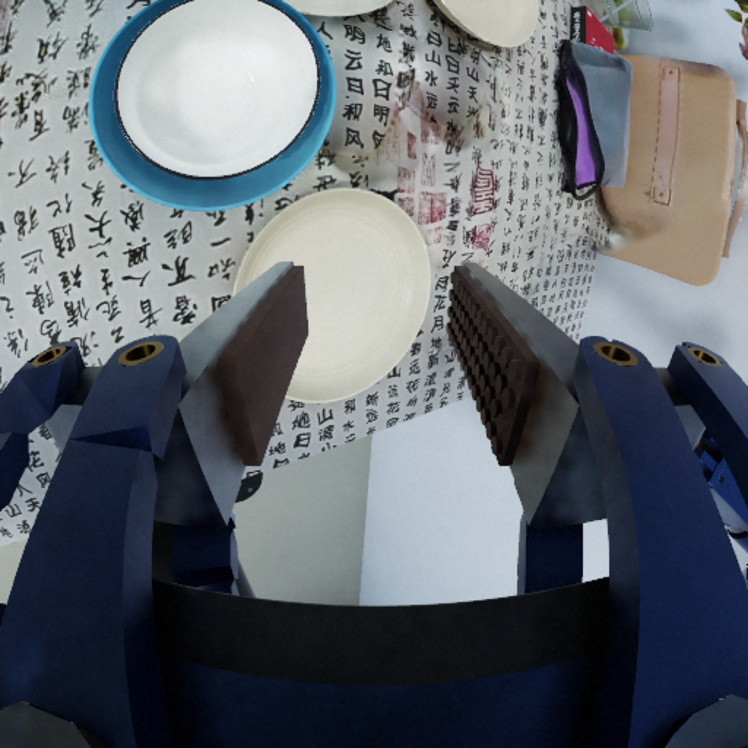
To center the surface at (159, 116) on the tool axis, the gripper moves 5.3 inches left and 3.5 inches up.
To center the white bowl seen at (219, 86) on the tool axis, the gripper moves 4.0 inches left and 4.2 inches up.
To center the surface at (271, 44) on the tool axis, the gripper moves 2.6 inches left and 5.1 inches up.
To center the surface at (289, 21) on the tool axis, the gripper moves 1.9 inches left and 5.3 inches up.
